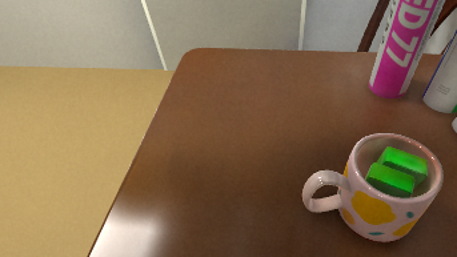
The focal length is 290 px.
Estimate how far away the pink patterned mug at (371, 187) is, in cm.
35.1
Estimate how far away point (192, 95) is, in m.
0.568
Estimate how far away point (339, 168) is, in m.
0.441
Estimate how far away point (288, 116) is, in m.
0.519
